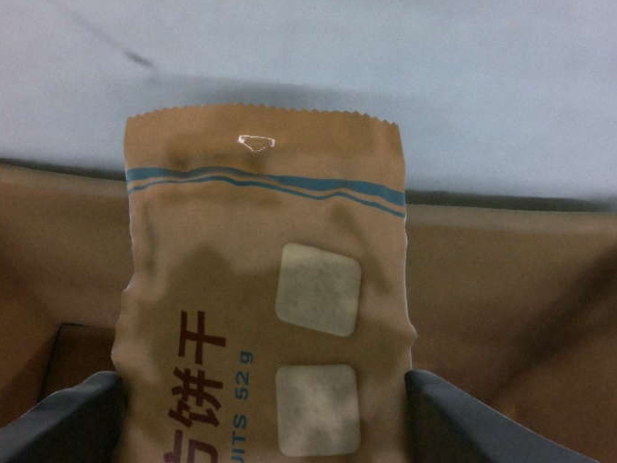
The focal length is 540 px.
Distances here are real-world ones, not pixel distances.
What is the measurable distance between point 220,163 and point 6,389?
0.225 meters

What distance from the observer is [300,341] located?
0.099 meters

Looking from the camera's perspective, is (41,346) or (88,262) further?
(41,346)

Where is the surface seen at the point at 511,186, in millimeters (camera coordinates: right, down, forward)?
(75, -16, 203)

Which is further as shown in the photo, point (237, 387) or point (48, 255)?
point (48, 255)

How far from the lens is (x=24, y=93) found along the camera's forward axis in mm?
162

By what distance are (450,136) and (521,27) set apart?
45 millimetres

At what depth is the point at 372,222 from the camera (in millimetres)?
108

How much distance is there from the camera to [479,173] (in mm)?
195

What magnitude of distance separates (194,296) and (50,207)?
0.407 ft

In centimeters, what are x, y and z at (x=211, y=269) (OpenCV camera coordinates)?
(-1.8, 0.7, 10.0)

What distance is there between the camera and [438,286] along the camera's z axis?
0.227m

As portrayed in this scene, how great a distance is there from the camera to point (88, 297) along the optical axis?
0.284 meters

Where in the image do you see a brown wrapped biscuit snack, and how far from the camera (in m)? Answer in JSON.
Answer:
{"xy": [243, 287], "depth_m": 0.100}

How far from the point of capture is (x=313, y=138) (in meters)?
0.115

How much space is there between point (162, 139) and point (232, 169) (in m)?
0.019

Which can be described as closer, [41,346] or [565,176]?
[565,176]

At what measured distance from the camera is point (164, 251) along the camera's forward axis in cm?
10.2
